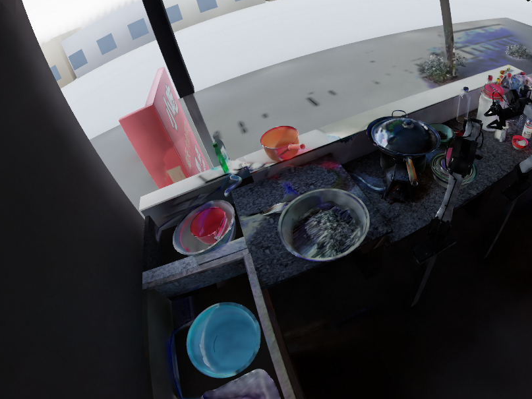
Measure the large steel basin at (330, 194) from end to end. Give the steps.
Real size ~ 35.0 cm
Edges: (278, 234), (369, 216)
Size in the image = sqrt((369 - 278)**2 + (234 - 216)**2) = 93 px
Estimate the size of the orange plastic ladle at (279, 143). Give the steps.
Real size ~ 18.8 cm
Edges: (265, 151), (298, 134)
Size in the image = sqrt((298 - 265)**2 + (151 - 134)**2) = 37 px
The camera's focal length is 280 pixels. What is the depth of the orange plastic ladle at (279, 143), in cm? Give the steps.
Depth = focal length * real size / size in the image = 280 * 18.8 / 37 = 142.3 cm
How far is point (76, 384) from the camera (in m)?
0.440
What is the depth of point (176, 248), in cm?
124.0
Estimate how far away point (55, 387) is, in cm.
36.5
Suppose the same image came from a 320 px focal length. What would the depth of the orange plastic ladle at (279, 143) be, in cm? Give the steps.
Depth = focal length * real size / size in the image = 320 * 18.8 / 37 = 162.6 cm
